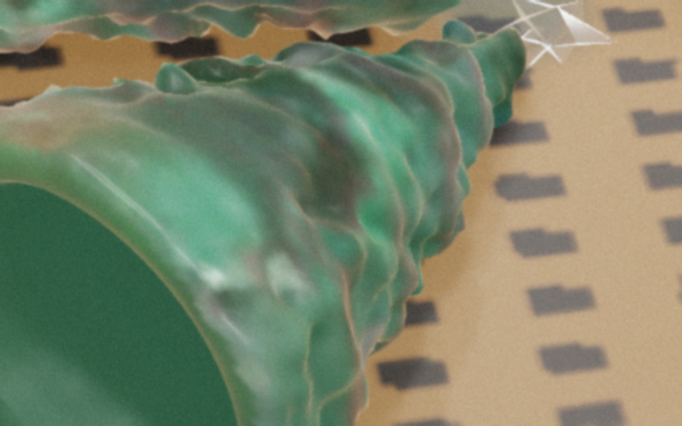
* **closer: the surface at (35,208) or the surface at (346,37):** the surface at (35,208)
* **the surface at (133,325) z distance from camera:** 586 millimetres
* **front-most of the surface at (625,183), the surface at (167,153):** the surface at (167,153)
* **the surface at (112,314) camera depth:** 584 millimetres
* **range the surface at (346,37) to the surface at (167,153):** 160 millimetres
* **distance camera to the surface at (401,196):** 573 millimetres
